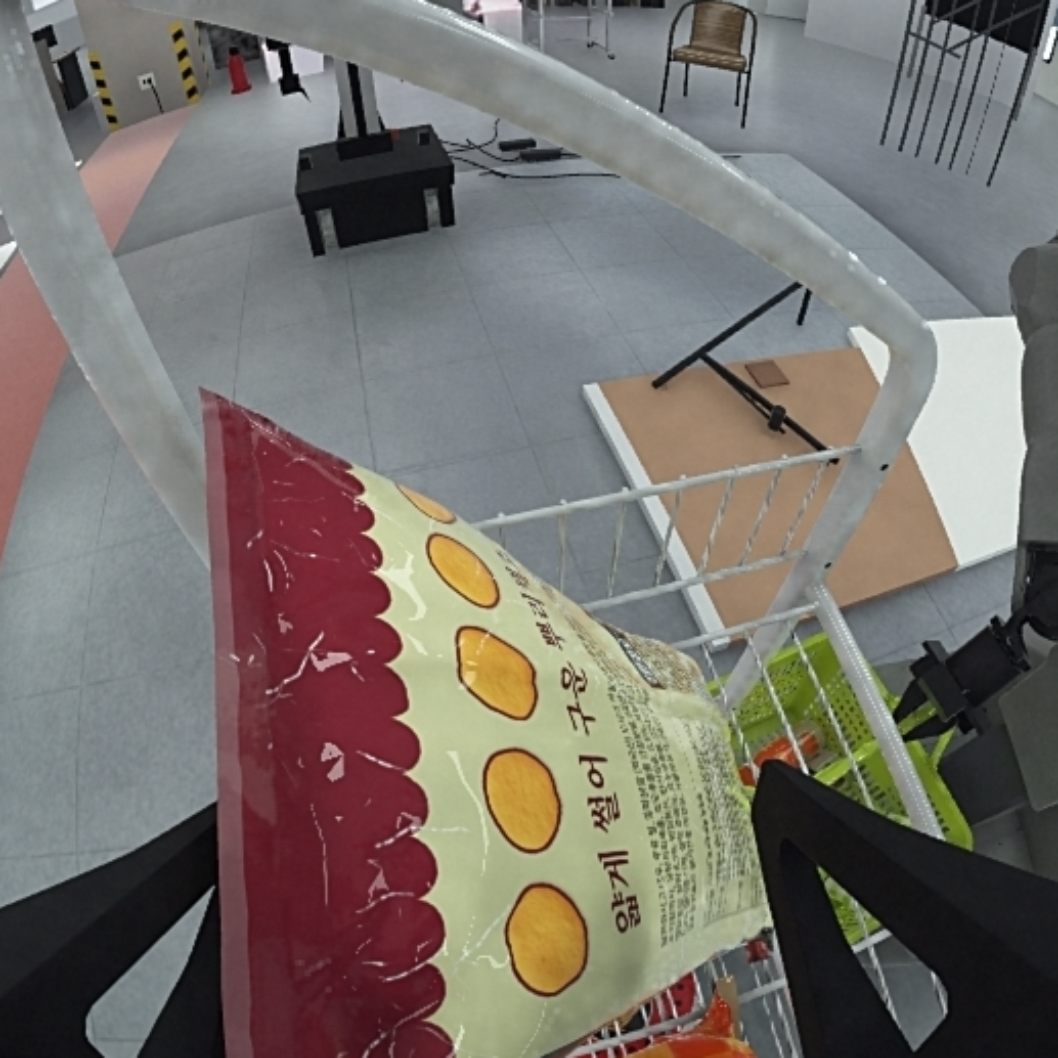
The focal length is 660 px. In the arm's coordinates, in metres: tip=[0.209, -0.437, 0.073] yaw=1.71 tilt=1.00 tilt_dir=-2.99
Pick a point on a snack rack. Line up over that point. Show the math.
Snack rack: pixel (305, 15)
Going straight down, the gripper lands at: (510, 813)
Offset right in the picture: about -0.031 m
Offset up in the picture: about 0.098 m
Picture right, in the arm's axes = (cos(yaw), sin(yaw)) = (cos(1.71), sin(1.71)) = (-0.139, 0.990)
Picture up, in the arm's axes = (-sin(yaw), cos(yaw)) = (-0.990, -0.139)
Move = offset right * picture right + offset up * picture up = -0.031 * (-0.139, 0.990) + 0.098 * (-0.990, -0.139) = (-0.093, -0.044) m
Goal = tip + move = (0.209, -0.437) + (-0.093, -0.044) = (0.116, -0.481) m
Length of the move = sqrt((-0.093)^2 + (-0.044)^2) = 0.103 m
Lined up before the move (within 0.02 m)? 0.103 >= 0.02, so no
